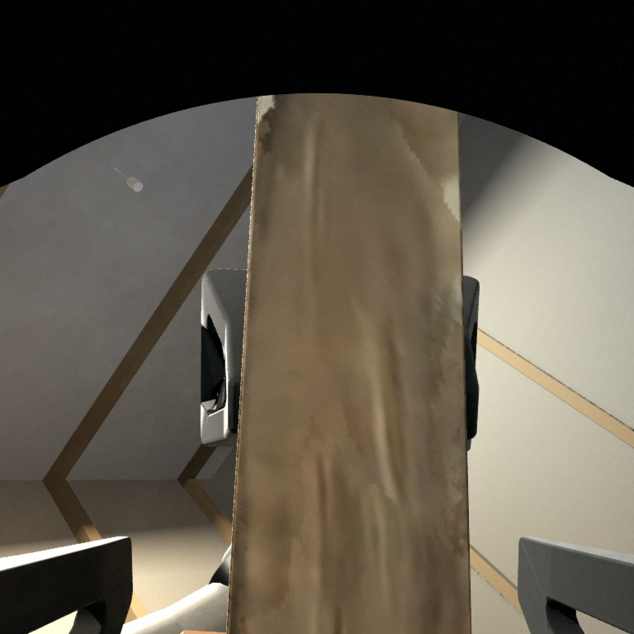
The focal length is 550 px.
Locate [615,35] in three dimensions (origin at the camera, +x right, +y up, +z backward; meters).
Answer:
(0.010, 0.009, -0.018)

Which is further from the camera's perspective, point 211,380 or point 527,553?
point 211,380

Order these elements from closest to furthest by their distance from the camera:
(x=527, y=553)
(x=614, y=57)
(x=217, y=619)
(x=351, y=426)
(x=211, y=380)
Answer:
(x=614, y=57), (x=527, y=553), (x=351, y=426), (x=211, y=380), (x=217, y=619)

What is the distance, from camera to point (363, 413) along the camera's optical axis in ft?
0.445

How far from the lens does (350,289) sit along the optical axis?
141mm

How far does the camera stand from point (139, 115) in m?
0.016

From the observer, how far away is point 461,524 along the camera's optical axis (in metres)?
0.132

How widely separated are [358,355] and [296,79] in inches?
4.85

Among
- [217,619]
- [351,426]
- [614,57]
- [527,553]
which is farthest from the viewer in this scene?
[217,619]

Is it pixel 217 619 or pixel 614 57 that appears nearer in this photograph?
pixel 614 57

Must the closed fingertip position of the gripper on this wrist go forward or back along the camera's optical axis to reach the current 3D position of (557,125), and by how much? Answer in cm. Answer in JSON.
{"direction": "back", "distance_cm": 10.4}

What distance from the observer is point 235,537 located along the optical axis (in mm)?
130

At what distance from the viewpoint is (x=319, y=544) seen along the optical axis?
13.0 centimetres

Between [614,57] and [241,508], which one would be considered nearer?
[614,57]

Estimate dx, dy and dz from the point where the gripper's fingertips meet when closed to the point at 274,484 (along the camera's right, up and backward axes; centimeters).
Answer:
(-1.2, 1.4, -1.2)

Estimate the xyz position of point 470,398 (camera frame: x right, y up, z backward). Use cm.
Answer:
(3.9, -2.1, -13.9)

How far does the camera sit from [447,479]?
13.3 cm

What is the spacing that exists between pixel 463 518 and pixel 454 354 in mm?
40

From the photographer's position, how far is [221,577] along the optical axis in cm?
48.2

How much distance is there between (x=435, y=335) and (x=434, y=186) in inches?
1.59

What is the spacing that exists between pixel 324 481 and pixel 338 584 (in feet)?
0.077

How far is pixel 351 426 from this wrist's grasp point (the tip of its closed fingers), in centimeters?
3.2

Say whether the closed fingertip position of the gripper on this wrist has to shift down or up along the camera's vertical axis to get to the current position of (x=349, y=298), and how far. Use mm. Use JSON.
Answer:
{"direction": "up", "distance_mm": 59}

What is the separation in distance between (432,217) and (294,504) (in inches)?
3.19

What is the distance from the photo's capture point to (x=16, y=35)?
18mm

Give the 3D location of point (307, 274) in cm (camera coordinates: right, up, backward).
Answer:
(-0.2, 1.1, -14.2)

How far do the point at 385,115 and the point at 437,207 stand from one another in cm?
3.0
